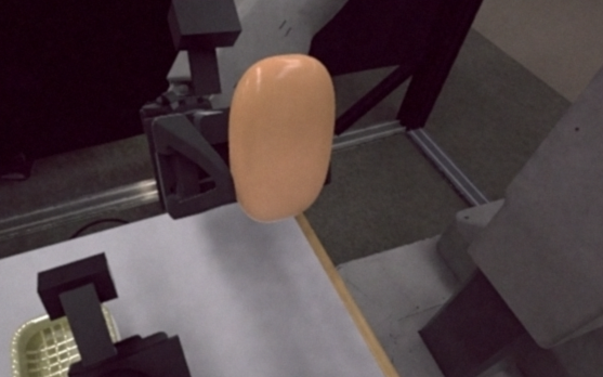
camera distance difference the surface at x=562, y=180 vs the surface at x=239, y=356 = 7 cm.
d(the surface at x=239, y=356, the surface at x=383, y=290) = 54 cm.
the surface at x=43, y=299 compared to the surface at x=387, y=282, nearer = The surface at x=43, y=299.
